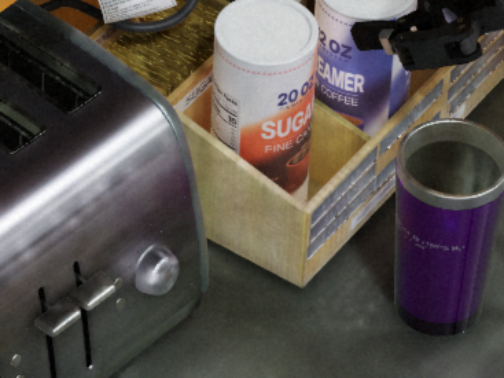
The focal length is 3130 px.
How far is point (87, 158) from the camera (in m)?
2.169
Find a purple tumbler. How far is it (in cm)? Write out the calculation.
Pixel: (467, 165)
Edge pixels: (451, 335), (454, 118)
Apparent size = sqrt((454 - 451)^2 + (335 - 118)^2) = 217 px
Physical size: about 17.0 cm
Distance = focal length * physical size / apparent size = 3130 * 17.0 / 217 = 245.2 cm
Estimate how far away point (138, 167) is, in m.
2.193
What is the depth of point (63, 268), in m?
2.157
